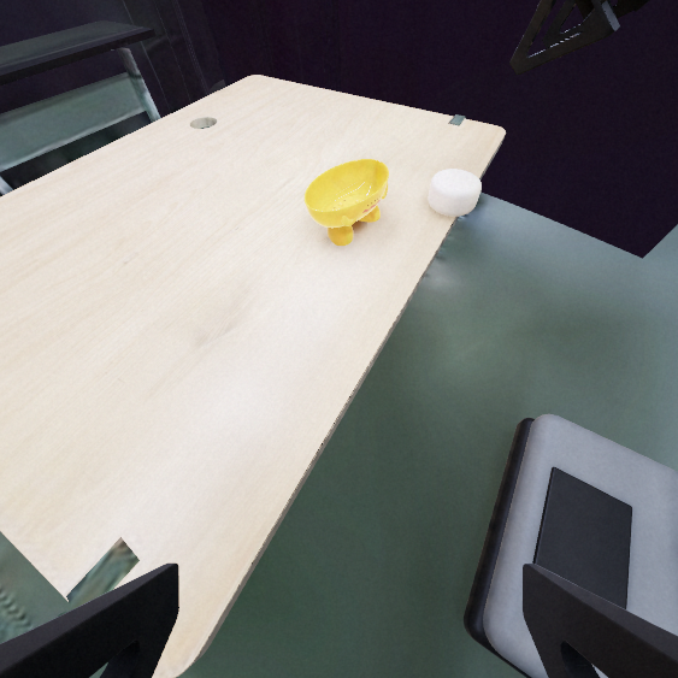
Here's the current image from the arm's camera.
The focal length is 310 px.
- Determine the distance from the spot at pixel column 587, row 674 to the white rounded disc at column 461, row 200. Give it in inches.
- Measured point to point, the spot at pixel column 587, row 674 and the white rounded disc at column 461, row 200 are 16.2 inches apart.
- the depth at the yellow soap dish at column 343, row 195 (inches)?
- The yellow soap dish at column 343, row 195 sits 15.6 inches from the camera.
- Does the white rounded disc at column 461, row 200 fall at a range of less than 9.1 inches from the camera? (yes/no)
- no
- Q: distance between the spot at pixel column 591, row 569 and the yellow soap dish at column 343, row 195 (inches)?
- The estimated distance from the yellow soap dish at column 343, row 195 to the spot at pixel column 591, row 569 is 29.9 inches.
